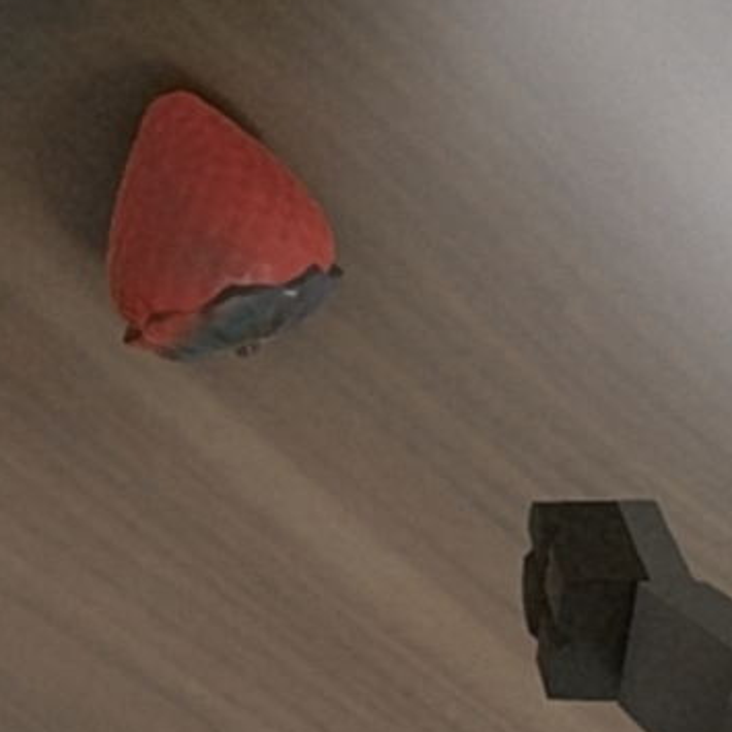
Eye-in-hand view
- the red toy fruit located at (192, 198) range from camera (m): 0.21
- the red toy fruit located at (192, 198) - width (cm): 4
